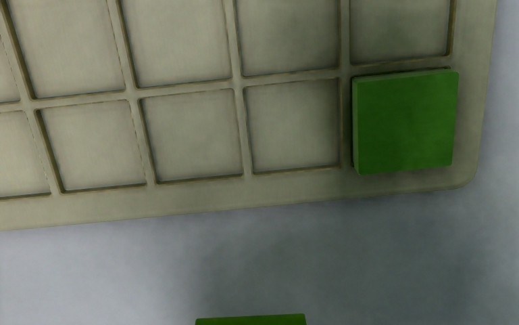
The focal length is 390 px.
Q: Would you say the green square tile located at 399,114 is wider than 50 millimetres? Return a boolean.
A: false
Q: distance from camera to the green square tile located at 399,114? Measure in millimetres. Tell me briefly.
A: Looking through the camera, the green square tile located at 399,114 is about 99 millimetres away.
